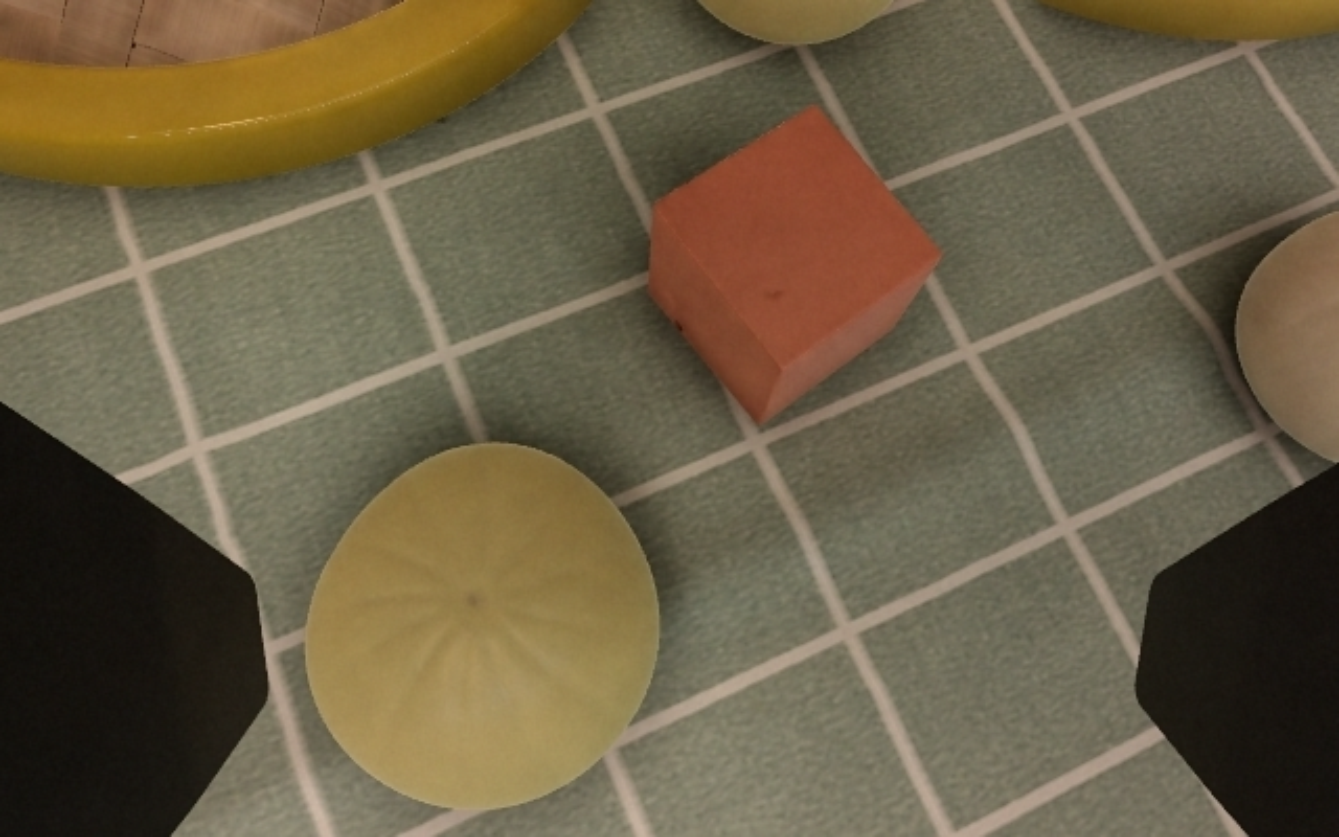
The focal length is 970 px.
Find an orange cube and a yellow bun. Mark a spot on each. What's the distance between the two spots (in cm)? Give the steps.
Orange cube: pixel (773, 325), depth ~ 15.5 cm
Yellow bun: pixel (469, 566), depth ~ 13.7 cm
Difference across the image ~ 5.7 cm
Depth difference = 15.5 - 13.7 = 1.8 cm
Straight-line distance = sqrt(difference across the image**2 + depth difference**2) = sqrt(5.7**2 + 1.8**2) = 6.0 cm
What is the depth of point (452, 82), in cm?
19.1
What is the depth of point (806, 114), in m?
0.167
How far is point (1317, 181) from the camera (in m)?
0.211
